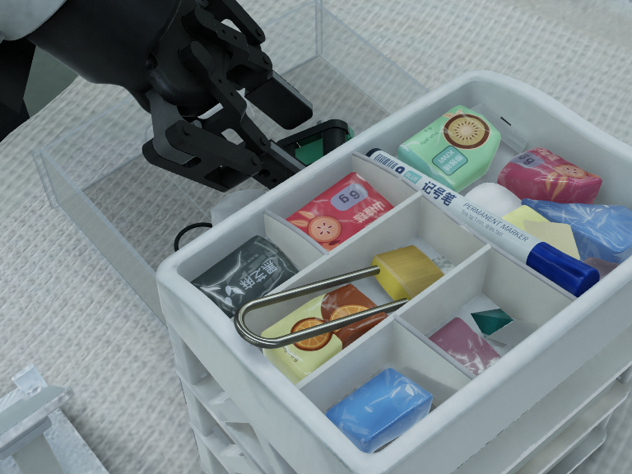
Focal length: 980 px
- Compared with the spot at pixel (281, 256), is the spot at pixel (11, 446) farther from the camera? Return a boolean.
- true
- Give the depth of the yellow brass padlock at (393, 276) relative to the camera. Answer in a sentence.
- The yellow brass padlock at (393, 276) lies at roughly 45.3 cm from the camera.
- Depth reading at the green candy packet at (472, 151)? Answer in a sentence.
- The depth of the green candy packet at (472, 151) is 50.3 cm.
